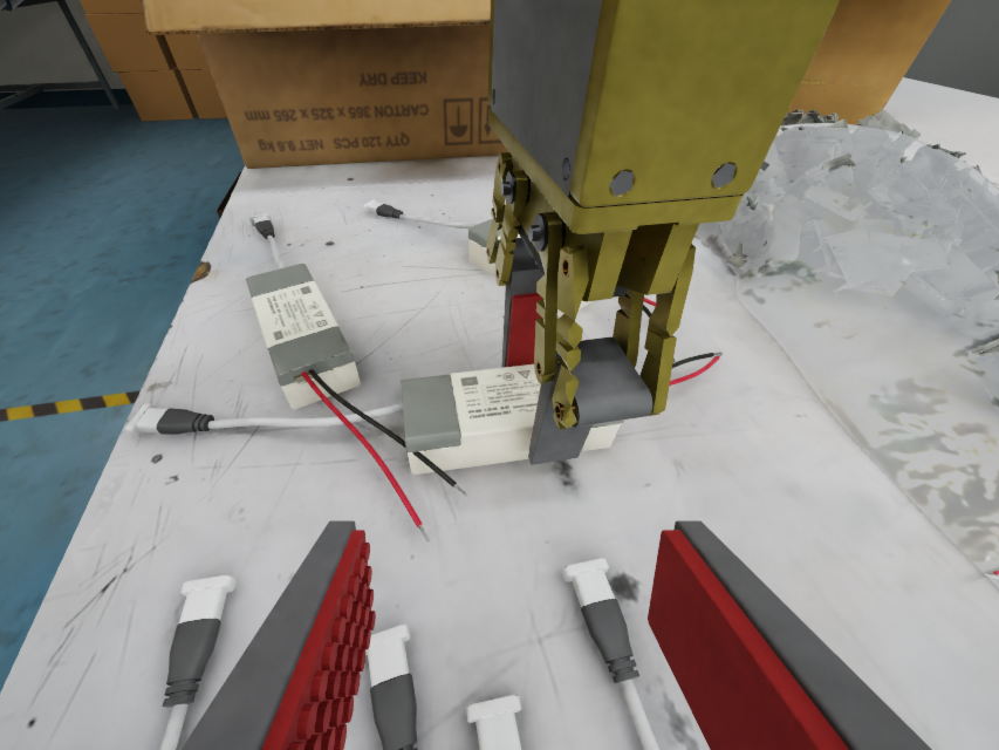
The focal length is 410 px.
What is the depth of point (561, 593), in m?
0.162
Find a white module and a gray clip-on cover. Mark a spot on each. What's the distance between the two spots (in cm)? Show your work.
White module: at (288, 321), depth ~ 23.7 cm
Gray clip-on cover: at (306, 355), depth ~ 21.7 cm
Offset across the image ~ 2.8 cm
Depth offset = 23.7 - 21.7 = 2.0 cm
Distance = sqrt(offset across the image**2 + depth offset**2) = sqrt(2.8**2 + 2.0**2) = 3.4 cm
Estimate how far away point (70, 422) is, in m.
1.198
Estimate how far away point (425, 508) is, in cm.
18.7
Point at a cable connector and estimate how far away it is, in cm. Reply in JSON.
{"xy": [204, 606], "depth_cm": 15.1}
